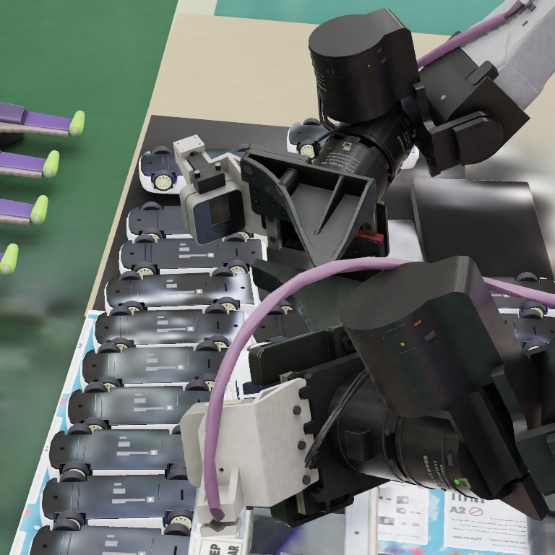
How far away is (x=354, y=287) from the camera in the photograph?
1394mm

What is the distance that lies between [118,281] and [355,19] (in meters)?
0.355

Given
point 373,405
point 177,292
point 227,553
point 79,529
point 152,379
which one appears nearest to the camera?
point 373,405

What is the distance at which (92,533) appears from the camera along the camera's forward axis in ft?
4.449

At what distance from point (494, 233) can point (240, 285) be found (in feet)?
0.868

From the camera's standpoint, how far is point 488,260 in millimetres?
1715

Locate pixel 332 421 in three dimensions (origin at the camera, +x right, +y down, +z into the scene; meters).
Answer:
(0.029, 0.076, 1.020)

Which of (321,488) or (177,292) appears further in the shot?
(177,292)

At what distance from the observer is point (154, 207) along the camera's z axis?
5.703 ft

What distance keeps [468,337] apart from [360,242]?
1.360ft

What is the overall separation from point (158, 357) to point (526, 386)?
58.7 centimetres

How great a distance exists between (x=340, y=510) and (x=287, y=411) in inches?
8.87

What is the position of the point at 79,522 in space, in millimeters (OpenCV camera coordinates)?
(-141, 174, 1369)

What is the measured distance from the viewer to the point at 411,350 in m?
0.962

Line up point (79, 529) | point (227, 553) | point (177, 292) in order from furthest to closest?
point (177, 292), point (79, 529), point (227, 553)

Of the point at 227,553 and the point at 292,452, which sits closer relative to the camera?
the point at 292,452

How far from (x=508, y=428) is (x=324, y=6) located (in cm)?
127.1

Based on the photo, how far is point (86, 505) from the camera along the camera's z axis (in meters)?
1.382

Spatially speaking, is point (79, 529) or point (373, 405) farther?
point (79, 529)

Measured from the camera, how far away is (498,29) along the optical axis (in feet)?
4.710

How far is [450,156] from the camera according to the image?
56.44 inches

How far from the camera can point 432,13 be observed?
221.0 centimetres

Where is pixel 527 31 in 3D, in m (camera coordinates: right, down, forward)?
(0.185, -0.182, 1.421)
